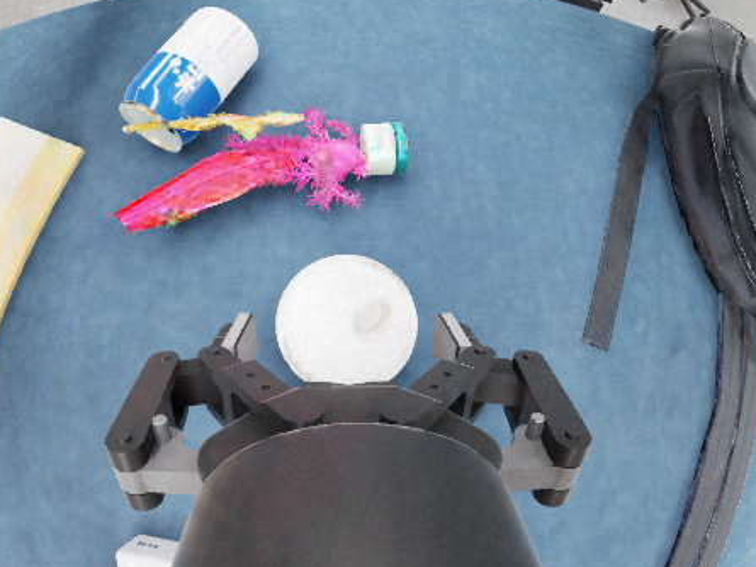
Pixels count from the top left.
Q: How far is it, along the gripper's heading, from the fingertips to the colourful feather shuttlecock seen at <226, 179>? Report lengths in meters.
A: 0.076 m
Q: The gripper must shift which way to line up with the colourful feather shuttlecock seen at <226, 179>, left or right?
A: left
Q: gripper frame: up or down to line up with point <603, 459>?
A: down
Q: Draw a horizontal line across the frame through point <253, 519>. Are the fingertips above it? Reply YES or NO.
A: YES
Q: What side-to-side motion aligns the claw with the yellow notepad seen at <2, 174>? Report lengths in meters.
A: left: 0.318 m
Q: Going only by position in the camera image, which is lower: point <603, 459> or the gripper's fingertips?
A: point <603, 459>
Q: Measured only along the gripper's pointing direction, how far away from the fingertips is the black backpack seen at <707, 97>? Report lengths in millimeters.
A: 116 mm
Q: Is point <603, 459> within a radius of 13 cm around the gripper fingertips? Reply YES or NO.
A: NO
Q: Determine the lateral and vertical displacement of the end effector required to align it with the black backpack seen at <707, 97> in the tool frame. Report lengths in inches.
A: right: 14.1 in / up: 6.6 in
